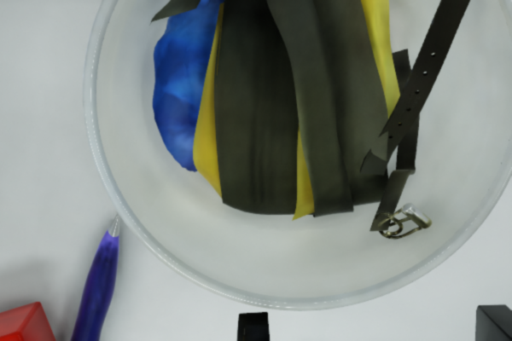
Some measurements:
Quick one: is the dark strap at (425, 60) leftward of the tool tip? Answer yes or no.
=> No
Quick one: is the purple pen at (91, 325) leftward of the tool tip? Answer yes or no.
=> Yes
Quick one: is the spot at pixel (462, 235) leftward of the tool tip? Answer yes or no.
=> No
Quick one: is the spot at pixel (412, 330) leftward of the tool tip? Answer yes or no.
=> No
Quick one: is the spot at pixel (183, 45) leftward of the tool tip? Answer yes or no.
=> Yes
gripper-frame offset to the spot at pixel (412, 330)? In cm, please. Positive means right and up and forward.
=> (3.8, -3.9, 9.4)
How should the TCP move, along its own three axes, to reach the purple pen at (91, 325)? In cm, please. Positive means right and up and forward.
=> (-8.9, -3.1, 7.9)
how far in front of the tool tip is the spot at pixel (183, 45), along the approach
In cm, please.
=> 4.2
